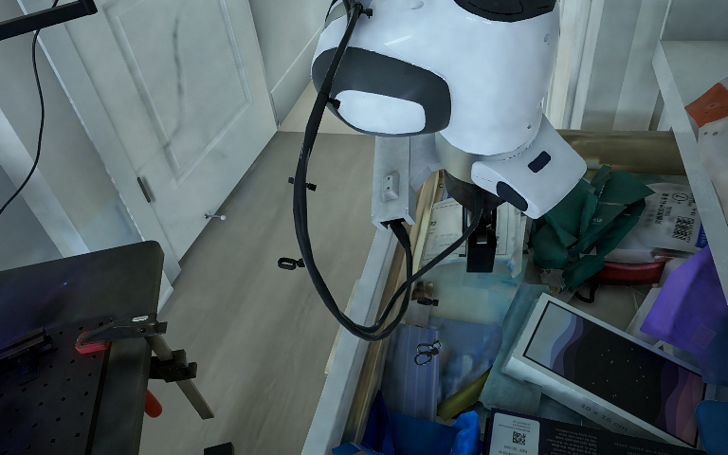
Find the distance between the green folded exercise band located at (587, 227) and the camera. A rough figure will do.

About 0.7 m.

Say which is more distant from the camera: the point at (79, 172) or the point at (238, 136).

That's the point at (238, 136).

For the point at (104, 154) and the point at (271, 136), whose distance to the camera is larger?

Farther: the point at (271, 136)

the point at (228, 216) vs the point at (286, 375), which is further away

Probably the point at (228, 216).

